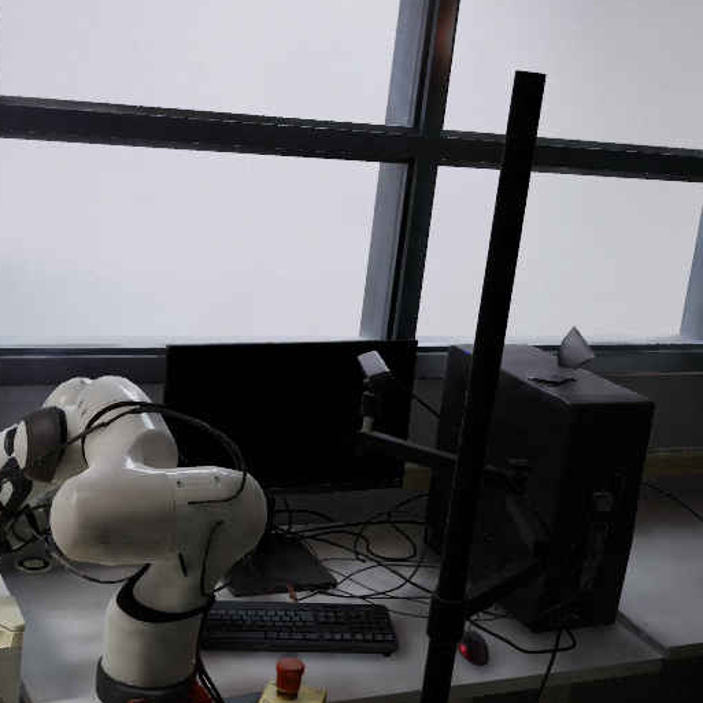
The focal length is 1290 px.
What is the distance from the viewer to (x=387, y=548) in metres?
2.964

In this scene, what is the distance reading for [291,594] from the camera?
2.604 m

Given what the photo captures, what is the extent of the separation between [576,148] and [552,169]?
74mm

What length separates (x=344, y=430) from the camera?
2.696m

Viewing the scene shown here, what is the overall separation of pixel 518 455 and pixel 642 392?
89.8 centimetres

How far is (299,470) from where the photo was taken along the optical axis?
2668 mm

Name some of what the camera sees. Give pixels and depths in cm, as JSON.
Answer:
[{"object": "keyboard", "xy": [358, 622], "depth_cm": 250.9}, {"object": "computer mouse", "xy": [476, 655], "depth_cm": 245.0}]

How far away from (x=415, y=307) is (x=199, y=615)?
1.595m

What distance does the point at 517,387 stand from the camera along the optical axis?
8.736 ft

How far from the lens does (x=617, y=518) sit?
8.634 feet

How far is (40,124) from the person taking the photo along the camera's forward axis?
253.9 centimetres

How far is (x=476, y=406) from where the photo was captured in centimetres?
143.0

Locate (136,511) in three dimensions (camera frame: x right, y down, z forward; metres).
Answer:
(-0.242, 0.180, 1.453)

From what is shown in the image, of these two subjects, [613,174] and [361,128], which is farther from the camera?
[613,174]

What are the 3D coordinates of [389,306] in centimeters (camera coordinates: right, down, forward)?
(9.0, -10.6, 302.8)

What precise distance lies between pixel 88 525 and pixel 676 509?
234.0cm

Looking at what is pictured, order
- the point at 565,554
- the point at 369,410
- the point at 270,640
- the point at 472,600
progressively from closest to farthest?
the point at 472,600 < the point at 369,410 < the point at 270,640 < the point at 565,554
